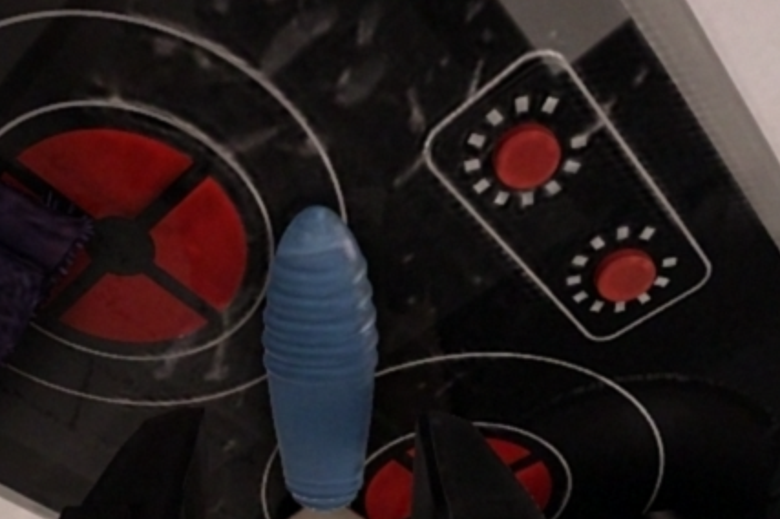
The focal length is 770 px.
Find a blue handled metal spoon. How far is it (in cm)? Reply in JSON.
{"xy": [326, 357], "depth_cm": 15.2}
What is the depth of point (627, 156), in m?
0.142
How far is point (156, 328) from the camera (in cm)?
16.9
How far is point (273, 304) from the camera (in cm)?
15.0
